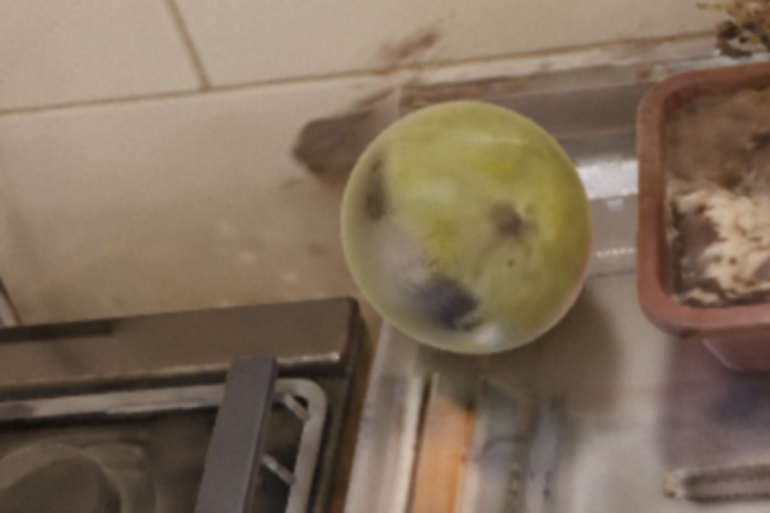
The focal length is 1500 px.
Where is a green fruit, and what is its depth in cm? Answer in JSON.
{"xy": [447, 265], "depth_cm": 59.5}
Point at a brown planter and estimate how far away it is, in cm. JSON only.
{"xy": [760, 190], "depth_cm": 64.9}
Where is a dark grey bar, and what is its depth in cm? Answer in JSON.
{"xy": [236, 465], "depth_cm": 64.9}
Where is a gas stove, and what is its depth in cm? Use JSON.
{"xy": [311, 393], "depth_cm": 71.0}
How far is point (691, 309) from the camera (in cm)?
58.3
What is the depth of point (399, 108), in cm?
75.0
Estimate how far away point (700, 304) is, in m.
0.589
